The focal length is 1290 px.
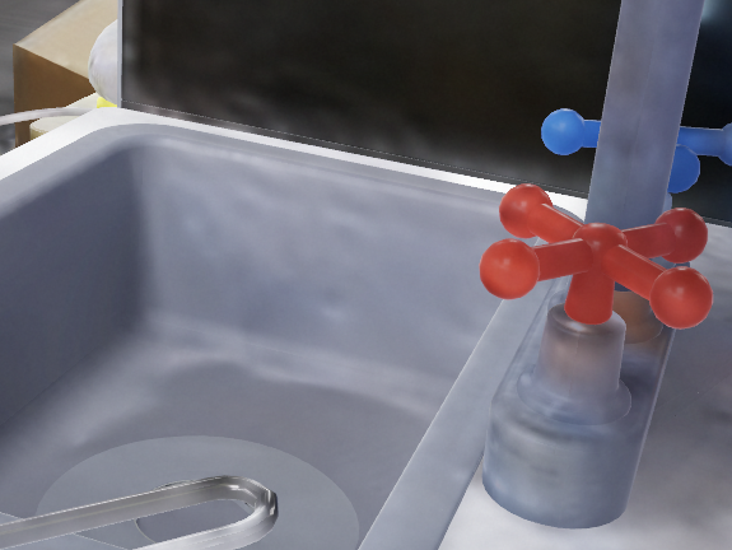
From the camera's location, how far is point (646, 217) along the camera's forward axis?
1.000 feet

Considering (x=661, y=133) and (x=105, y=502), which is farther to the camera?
(x=661, y=133)

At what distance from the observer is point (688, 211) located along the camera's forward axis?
281 mm

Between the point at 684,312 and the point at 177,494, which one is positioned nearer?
the point at 177,494

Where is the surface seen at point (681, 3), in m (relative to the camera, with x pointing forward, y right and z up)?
(0.283, 0.069, 0.060)

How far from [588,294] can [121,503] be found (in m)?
0.11

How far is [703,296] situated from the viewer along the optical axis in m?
0.25

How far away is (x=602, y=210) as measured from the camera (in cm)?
30.6

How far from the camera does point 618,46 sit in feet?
0.97

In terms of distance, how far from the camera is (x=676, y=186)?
12.74 inches

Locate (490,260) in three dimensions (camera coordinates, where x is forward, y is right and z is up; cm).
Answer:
(25.5, 2.5, 0.3)

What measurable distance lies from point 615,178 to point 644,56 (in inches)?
1.17

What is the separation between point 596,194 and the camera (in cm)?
30.7

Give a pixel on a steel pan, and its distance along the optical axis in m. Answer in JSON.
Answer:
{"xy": [231, 486], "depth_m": 0.229}

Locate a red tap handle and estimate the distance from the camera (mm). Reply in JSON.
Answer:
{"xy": [677, 303], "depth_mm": 248}

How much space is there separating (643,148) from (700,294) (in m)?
0.06

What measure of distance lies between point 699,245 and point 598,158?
0.122 ft

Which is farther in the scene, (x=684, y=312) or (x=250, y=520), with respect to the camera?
(x=684, y=312)

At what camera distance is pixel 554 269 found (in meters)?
0.26
